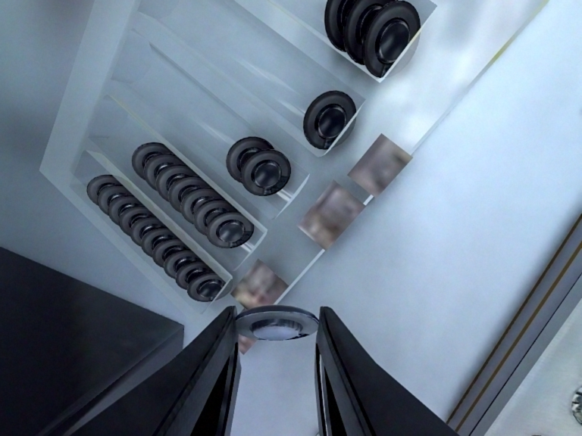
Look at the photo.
Which one is deeper in the image, the point at column 381, row 265 or the point at column 380, row 9?

the point at column 381, row 265

Is the point at column 542, row 345 or is the point at column 411, row 335 the farther one from the camera?

the point at column 411, row 335

I'm checking: the point at column 400, row 24 further than 6.2 cm from the camera? (Y/N)

Y

Nearer to camera: the point at column 518, row 238, or the point at column 334, row 329?

the point at column 334, row 329

Based on this photo, what's the distance between the point at column 334, row 329 and the point at column 380, row 9? Round it.

14 cm

